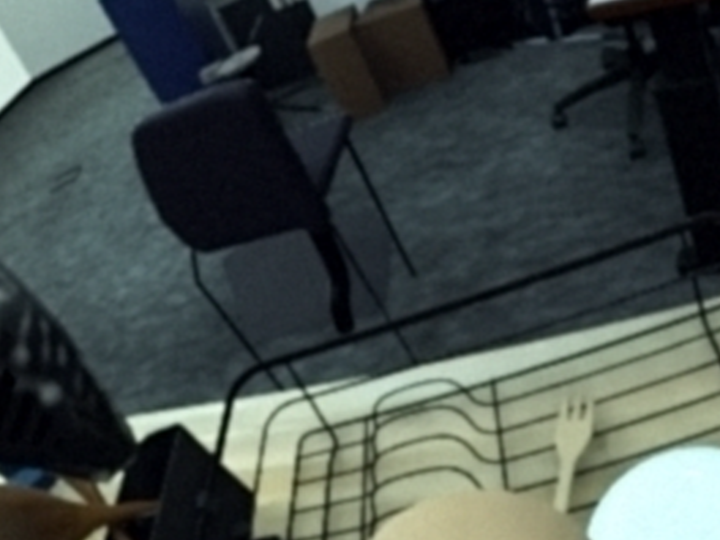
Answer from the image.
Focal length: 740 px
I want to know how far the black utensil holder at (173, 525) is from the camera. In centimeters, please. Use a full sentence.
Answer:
The distance from the camera to the black utensil holder at (173, 525) is 45.1 centimetres.
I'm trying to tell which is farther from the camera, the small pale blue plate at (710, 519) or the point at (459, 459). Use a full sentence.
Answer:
Of the small pale blue plate at (710, 519) and the point at (459, 459), the more remote from the camera is the point at (459, 459).
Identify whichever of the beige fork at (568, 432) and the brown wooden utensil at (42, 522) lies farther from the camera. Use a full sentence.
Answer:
Checking the beige fork at (568, 432) against the brown wooden utensil at (42, 522), the farther from the camera turns out to be the beige fork.
